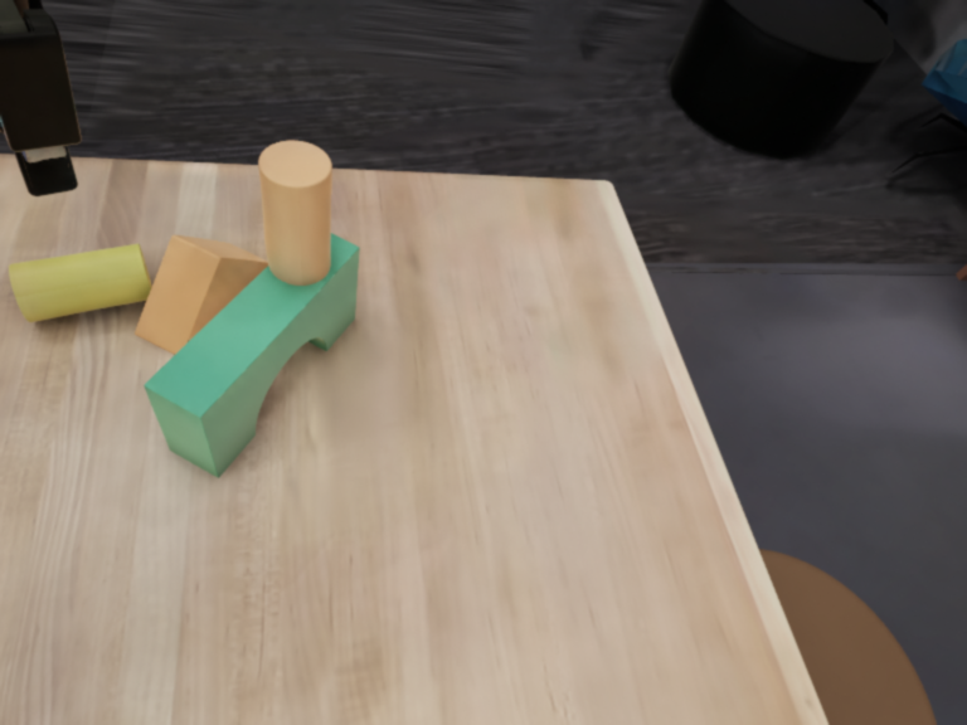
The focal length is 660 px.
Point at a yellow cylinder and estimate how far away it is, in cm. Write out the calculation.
Pixel: (90, 286)
Edge pixels: (75, 254), (86, 310)
Size in the image = √((86 - 75)² + (310 - 254)²) = 57 px
True size ≈ 3.7 cm
Distance = focal length × true size / size in the image = 660 × 3.7 / 57 = 42.8 cm
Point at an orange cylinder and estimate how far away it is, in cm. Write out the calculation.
Pixel: (296, 253)
Edge pixels: (295, 140), (295, 285)
Size in the image = 285 - 140 = 145 px
True size ≈ 8.5 cm
Distance = focal length × true size / size in the image = 660 × 8.5 / 145 = 38.7 cm
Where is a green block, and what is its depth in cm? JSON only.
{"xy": [204, 414], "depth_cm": 34.6}
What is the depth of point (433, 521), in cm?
41.4
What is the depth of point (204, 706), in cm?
33.5
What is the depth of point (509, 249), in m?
0.566
